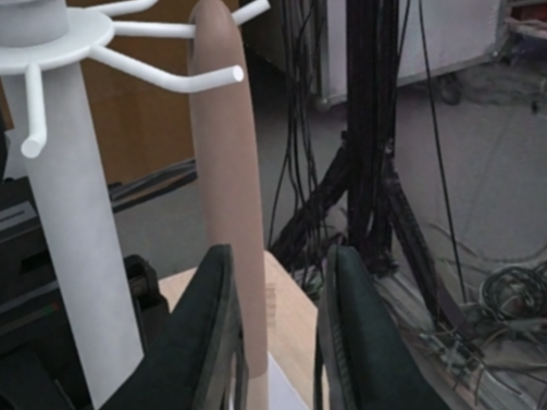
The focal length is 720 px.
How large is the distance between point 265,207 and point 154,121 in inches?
15.30

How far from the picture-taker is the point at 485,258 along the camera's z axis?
175.3 centimetres

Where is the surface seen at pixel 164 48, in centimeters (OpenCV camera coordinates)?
(-29.0, -41.8, 194.0)

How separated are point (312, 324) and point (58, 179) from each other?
1.812ft

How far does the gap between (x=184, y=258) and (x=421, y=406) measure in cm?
178.7

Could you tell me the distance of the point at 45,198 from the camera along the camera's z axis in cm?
19.0

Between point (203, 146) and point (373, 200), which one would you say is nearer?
point (203, 146)

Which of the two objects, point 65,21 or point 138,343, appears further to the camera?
point 138,343

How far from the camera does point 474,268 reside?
1732 mm

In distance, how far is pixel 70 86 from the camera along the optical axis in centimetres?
17.7

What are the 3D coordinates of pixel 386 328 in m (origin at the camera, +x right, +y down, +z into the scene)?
(0.014, 0.016, 0.091)

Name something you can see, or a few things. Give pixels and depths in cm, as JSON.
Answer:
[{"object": "white hook stand", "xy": [28, 24], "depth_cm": 16.5}]

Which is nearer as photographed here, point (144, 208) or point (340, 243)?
point (340, 243)

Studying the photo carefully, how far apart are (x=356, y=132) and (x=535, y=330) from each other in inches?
22.10

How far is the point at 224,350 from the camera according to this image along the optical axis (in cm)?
9.3

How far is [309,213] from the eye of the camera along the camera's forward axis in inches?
62.72

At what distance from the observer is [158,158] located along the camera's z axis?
81.03 inches

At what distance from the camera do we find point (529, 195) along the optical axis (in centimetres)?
197.3
